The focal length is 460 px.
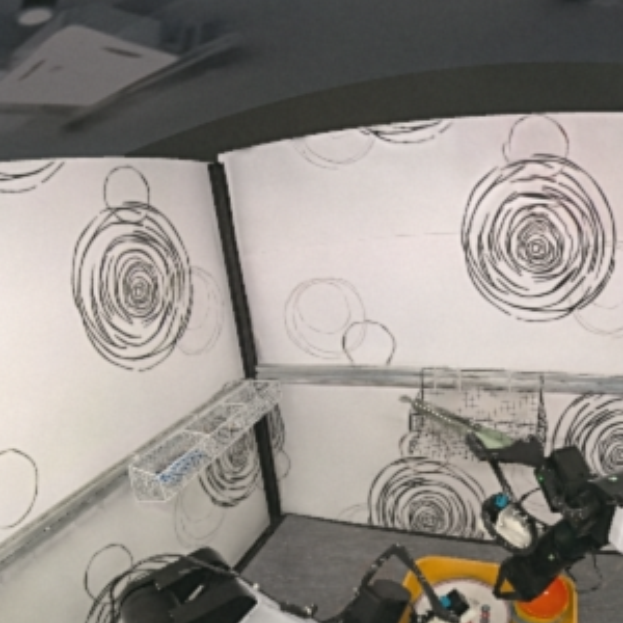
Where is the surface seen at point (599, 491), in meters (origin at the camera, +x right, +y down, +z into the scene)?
(0.304, 0.163, 0.389)

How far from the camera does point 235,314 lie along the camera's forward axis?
1.108 metres

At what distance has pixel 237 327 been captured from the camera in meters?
1.113

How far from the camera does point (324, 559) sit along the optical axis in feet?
3.177

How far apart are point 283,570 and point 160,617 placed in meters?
0.701

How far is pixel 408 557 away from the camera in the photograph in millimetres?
516

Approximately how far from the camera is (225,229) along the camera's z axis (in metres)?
1.077

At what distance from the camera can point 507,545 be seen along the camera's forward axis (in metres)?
0.473

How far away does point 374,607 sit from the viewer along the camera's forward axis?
0.482 metres

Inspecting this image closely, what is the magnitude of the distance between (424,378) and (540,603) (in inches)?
20.80

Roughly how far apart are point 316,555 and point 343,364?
18.15 inches

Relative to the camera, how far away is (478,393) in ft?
3.037

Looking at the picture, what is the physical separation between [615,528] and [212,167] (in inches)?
40.56

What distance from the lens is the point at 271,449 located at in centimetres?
118.3

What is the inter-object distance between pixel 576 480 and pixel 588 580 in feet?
1.868

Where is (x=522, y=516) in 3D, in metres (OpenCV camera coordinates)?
(0.286, 0.250, 0.522)

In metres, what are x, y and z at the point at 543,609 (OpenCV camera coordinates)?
(0.477, 0.536, 0.684)
